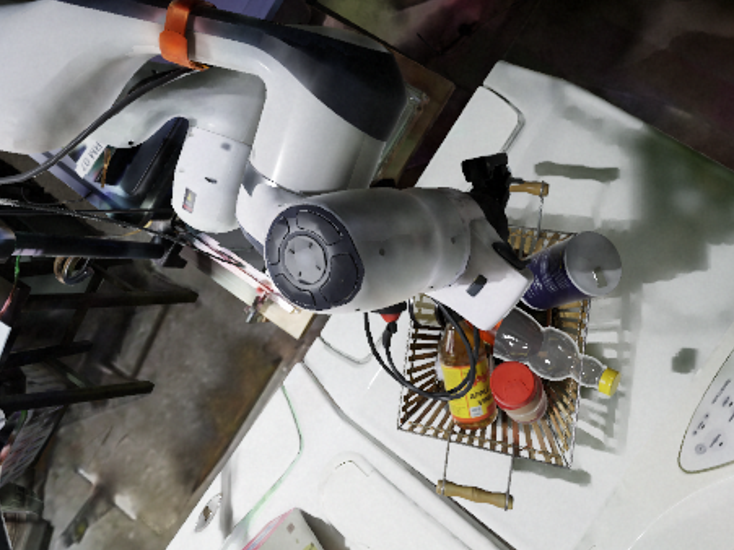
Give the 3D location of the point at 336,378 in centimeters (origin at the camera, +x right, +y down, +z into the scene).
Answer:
(-5.3, 18.4, 96.9)

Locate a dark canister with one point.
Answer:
[593, 262]

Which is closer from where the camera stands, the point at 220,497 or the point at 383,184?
the point at 383,184

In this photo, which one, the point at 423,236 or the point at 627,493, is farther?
the point at 627,493

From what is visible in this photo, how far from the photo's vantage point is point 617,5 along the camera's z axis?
162.1 centimetres

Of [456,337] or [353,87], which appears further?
[456,337]

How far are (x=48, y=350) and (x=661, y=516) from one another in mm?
1997

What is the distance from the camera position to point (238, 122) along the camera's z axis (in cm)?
67.2

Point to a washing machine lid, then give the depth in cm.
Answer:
[389, 516], 89.5 cm

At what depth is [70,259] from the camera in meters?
1.14

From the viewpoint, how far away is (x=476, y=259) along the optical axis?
0.41 m

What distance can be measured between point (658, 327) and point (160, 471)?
192.4 cm

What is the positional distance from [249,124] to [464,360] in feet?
1.42

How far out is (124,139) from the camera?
25.00 inches

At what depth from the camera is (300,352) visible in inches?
76.69

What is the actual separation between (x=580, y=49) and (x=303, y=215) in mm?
1691

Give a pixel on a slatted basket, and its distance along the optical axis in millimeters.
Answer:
(506, 503), 711 millimeters

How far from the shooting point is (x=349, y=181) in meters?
0.38

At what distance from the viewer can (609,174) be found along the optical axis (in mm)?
805

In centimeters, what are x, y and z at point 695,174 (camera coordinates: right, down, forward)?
(51.0, -15.5, 76.8)
